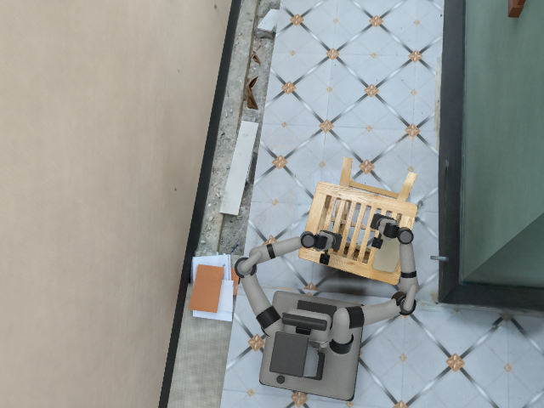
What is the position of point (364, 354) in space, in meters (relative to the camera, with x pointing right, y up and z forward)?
(0.484, -0.791, 2.893)

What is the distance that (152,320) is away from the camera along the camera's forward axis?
262.0cm

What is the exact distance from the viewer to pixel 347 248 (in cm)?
283.5

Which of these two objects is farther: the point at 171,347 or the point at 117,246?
the point at 171,347

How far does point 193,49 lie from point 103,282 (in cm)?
138.2

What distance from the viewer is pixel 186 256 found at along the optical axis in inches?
120.39

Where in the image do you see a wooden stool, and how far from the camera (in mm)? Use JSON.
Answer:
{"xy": [327, 195], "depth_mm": 2596}

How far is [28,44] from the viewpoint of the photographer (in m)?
1.50

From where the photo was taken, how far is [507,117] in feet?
6.80

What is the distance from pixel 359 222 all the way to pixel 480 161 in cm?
61.1

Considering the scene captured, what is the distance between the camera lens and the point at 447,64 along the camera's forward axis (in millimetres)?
3322

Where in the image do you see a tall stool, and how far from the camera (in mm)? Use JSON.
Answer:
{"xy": [344, 180], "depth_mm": 2884}

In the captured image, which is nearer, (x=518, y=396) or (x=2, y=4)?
(x=2, y=4)

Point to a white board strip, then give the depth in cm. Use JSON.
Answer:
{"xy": [236, 190], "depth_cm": 337.9}

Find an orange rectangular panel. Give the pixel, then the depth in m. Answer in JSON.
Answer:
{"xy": [208, 284], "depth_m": 3.085}

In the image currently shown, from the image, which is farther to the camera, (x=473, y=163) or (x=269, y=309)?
(x=473, y=163)

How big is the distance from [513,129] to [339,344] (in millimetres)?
1070

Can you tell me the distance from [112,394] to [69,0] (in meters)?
1.50

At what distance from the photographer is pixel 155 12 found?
235.3 cm

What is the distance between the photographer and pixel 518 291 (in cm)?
267.3

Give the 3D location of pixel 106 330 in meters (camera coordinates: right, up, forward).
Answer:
(-0.641, -0.489, 2.138)
